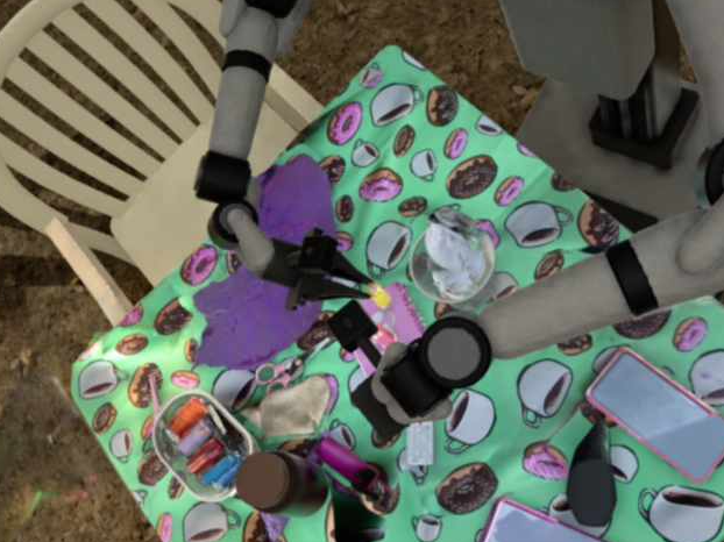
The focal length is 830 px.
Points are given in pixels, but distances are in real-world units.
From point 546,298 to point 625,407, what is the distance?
0.373 m

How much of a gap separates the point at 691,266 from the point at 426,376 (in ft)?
0.810

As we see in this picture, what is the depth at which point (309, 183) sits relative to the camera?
4.156 feet

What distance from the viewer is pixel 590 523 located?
3.152 ft

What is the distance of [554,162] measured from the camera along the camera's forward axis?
1613 millimetres

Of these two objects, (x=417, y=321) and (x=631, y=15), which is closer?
(x=631, y=15)

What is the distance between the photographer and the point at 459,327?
0.716m

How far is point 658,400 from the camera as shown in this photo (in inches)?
39.05

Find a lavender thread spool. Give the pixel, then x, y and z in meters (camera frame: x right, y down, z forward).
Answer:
(204, 429), at (-0.218, 0.220, 1.146)

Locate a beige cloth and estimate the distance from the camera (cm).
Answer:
(282, 408), 116.2 cm

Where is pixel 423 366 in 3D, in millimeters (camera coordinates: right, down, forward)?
(54, 84, 728)

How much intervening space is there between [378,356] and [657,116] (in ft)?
2.608

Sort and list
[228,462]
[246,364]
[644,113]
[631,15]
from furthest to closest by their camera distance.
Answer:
1. [644,113]
2. [246,364]
3. [228,462]
4. [631,15]

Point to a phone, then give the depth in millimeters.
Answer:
(707, 439), 961 millimeters

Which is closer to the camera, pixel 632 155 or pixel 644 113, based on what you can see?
pixel 644 113

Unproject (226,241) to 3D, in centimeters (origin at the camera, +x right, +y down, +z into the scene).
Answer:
(-16.8, -3.7, 102.2)

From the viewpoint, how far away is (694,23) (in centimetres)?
65.2

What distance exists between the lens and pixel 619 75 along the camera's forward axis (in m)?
1.042

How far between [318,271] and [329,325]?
0.107 metres

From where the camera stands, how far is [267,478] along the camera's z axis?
0.992m
